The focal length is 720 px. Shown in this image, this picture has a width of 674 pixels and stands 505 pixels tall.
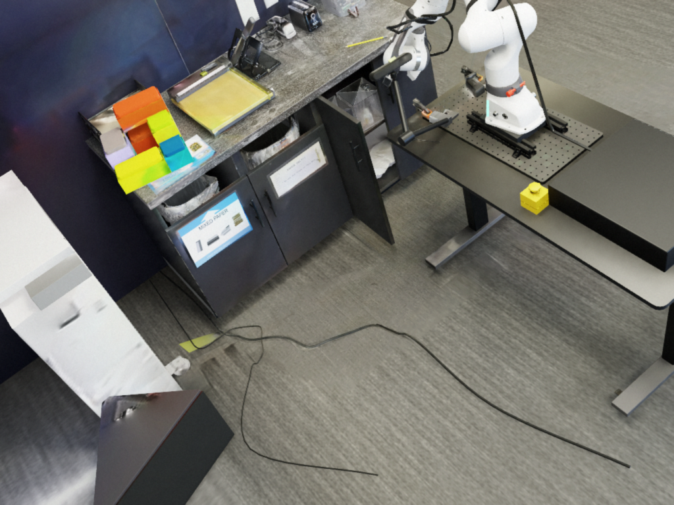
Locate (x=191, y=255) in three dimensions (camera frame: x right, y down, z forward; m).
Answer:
(-0.601, 0.012, 2.984)

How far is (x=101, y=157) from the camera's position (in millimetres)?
3003

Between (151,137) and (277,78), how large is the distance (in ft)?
1.932

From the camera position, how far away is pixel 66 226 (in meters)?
3.257

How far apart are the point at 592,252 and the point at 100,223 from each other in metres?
2.213

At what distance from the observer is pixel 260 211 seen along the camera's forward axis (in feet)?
10.167

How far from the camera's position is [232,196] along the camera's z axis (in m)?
2.964

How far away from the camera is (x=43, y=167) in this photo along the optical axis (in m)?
3.052

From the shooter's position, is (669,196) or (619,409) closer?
(669,196)

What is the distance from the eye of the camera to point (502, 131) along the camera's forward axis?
252.0 centimetres

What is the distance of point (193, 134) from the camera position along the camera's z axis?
2.940 metres

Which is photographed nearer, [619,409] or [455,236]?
[619,409]

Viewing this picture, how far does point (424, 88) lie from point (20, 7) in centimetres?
171.3

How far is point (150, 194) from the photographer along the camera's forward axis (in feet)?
9.013

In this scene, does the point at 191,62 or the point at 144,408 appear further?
the point at 191,62

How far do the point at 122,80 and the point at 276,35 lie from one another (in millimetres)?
721

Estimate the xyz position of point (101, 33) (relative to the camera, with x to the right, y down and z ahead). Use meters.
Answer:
(-0.951, -0.885, 2.924)
